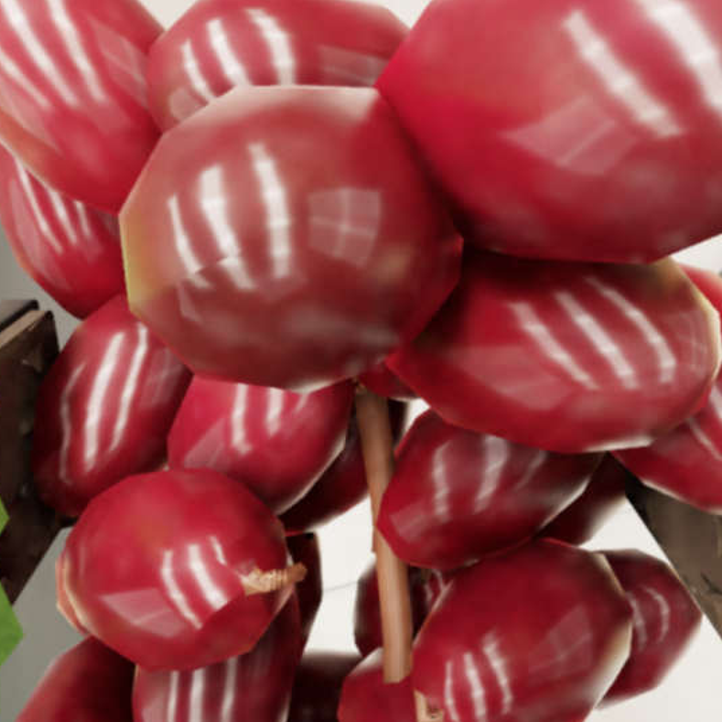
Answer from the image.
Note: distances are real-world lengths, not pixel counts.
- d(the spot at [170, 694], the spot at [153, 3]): 117.0 cm.
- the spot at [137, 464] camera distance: 7.2 cm.
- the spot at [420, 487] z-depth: 6.7 cm.
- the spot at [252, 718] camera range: 6.5 cm.
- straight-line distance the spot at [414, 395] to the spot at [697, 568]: 3.3 cm.
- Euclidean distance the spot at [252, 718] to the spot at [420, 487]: 2.7 cm.
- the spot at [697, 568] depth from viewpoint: 6.8 cm.
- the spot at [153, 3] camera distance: 104.0 cm.
